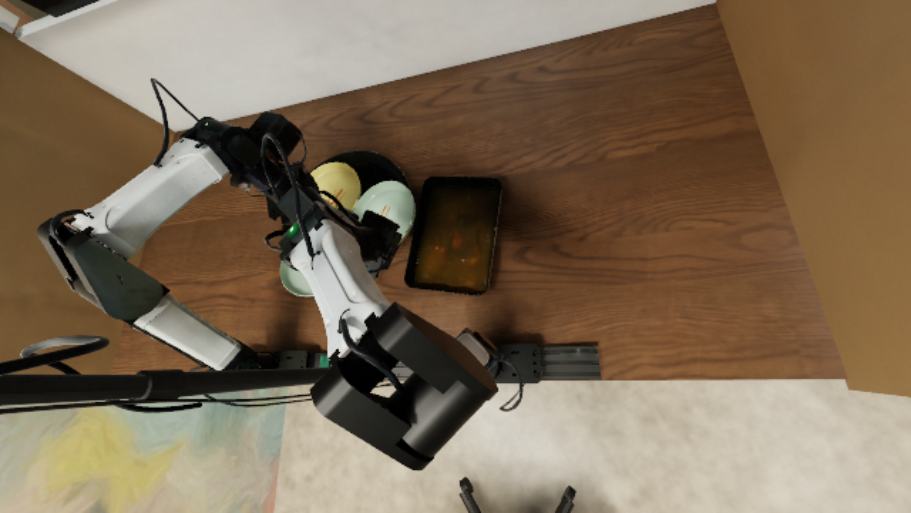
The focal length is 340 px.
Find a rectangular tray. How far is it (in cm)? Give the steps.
Location: (467, 204)
Edge pixels: (445, 291), (461, 176)
Size in the image = √((461 − 445)² + (291 − 176)²) = 116 px
Physical size ≈ 26.4 cm
Distance = focal length × physical size ÷ size in the image = 340 × 26.4 ÷ 116 = 77.4 cm
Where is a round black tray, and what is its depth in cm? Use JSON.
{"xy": [382, 171], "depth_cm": 88.4}
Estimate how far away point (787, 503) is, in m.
1.052
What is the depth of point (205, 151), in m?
0.487
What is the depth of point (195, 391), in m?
0.357
